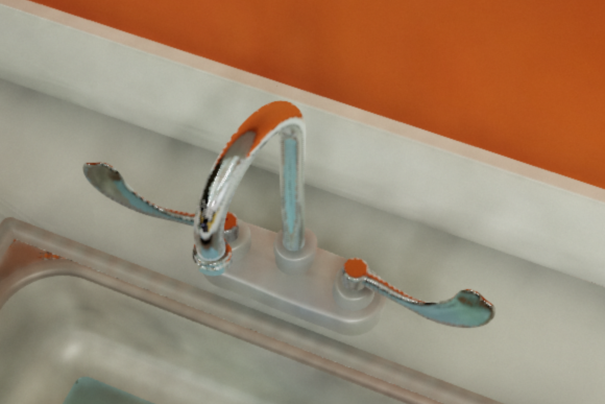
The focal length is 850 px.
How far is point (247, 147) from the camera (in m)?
0.442
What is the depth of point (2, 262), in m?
0.671
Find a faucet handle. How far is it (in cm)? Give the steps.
Location: (129, 198)
Edges: (83, 166), (183, 224)
Apparent span = √((183 − 83)² + (224 − 166)²) = 116 px
Actual span ≈ 8.3 cm
Distance = focal length × actual span / apparent span = 850 × 8.3 / 116 = 60.8 cm
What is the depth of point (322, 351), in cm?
64.1
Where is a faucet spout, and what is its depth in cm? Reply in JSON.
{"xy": [289, 119], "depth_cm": 46.9}
